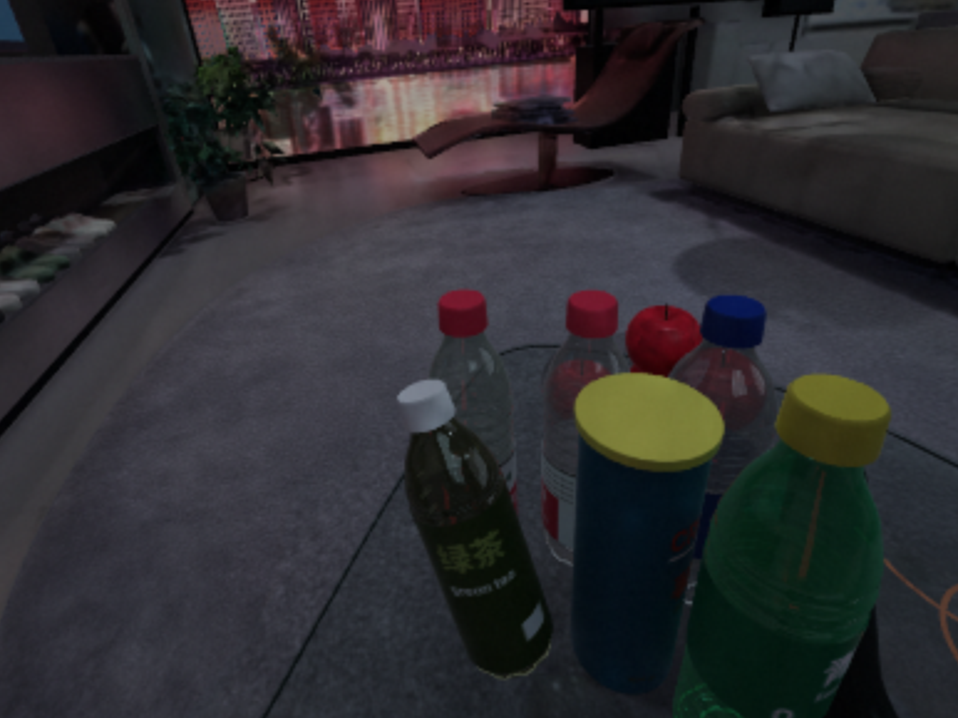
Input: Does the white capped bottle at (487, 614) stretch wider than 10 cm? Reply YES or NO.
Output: NO
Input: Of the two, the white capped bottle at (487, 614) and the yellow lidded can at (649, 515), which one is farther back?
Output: the white capped bottle
